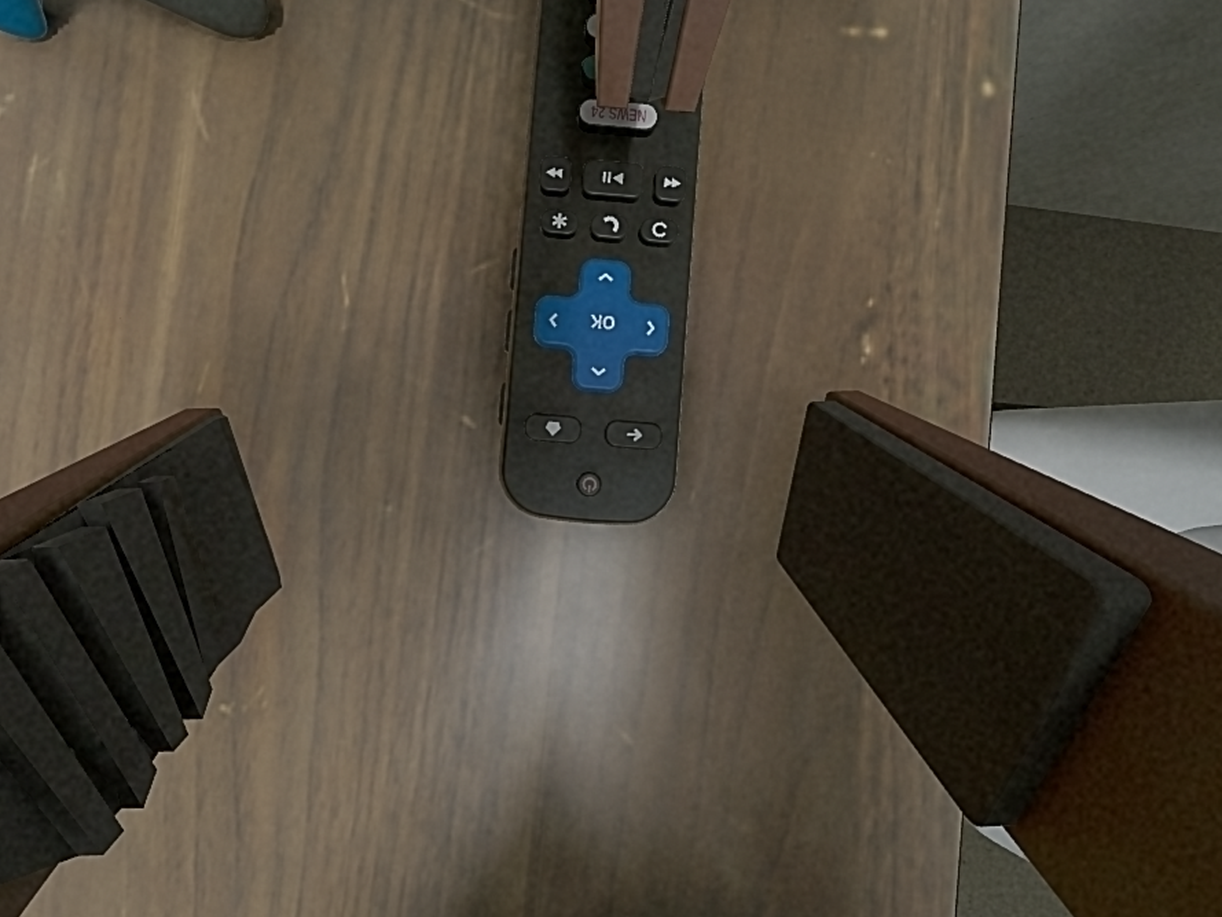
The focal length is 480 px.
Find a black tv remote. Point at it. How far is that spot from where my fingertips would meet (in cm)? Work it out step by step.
Where the fingertips would meet: pixel (531, 495), depth ≈ 6.7 cm
Black tv remote: pixel (589, 352), depth ≈ 10.4 cm
Ahead = object depth - fingertip depth = 10.4 - 6.7 = 3.7 cm
Right of the fingertips ≈ 1.1 cm
Down from the fingertips ≈ -2.5 cm
Distance = sqrt(ahead^2 + right^2 + down^2) = sqrt(3.7^2 + 1.1^2 + (-2.5)^2) = 4.6 cm
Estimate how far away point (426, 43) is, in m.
0.128
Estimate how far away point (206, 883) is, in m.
0.118
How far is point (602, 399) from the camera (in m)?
0.106
